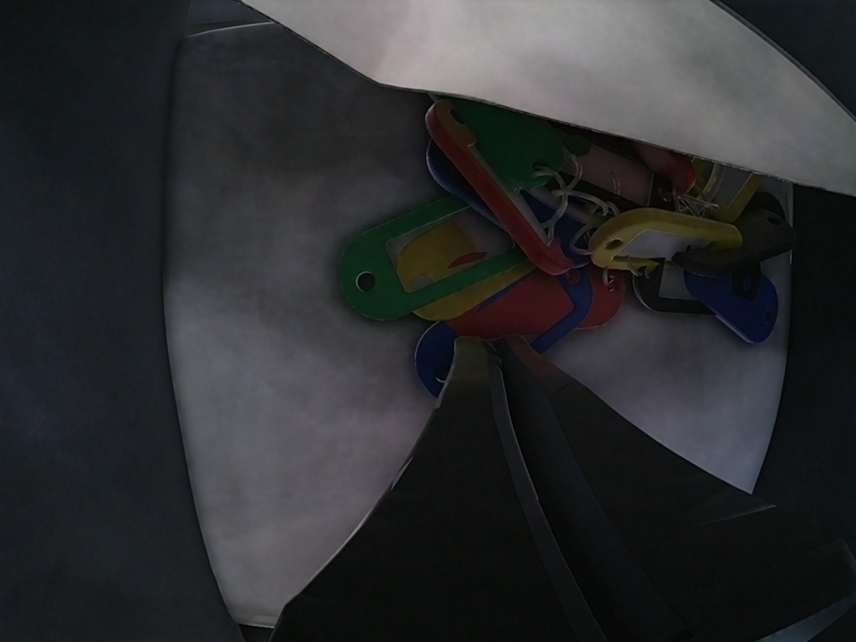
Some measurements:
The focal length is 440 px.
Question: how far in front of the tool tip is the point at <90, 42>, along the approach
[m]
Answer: Close to 0.013 m.

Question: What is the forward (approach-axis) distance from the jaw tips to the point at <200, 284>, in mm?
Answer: Roughly 16 mm.

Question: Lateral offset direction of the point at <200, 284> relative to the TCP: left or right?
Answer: Easy: left.

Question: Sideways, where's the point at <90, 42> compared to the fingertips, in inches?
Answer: That's 3.3 in to the left.

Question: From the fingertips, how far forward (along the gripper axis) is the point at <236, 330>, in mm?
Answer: 12 mm.

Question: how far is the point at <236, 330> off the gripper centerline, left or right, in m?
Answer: Roughly 0.057 m to the left.

